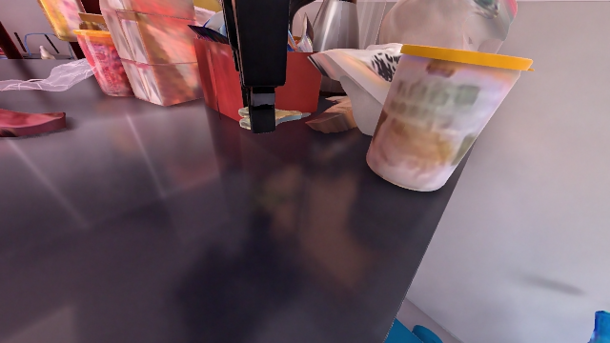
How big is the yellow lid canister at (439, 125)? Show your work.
True size ≈ 12.1 cm
Endpoints: (417, 190), (461, 62)
Size in the image = √((461 − 417)² + (190 − 62)²) = 135 px
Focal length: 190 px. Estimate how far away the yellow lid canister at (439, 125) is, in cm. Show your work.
Distance from the camera = focal length × true size / size in the image = 190 × 12.1 / 135 = 17.0 cm
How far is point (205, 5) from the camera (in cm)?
80.8
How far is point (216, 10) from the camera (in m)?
0.831
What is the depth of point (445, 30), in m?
0.300
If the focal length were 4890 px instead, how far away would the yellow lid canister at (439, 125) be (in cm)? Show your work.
Distance from the camera = focal length × true size / size in the image = 4890 × 12.1 / 135 = 438.3 cm
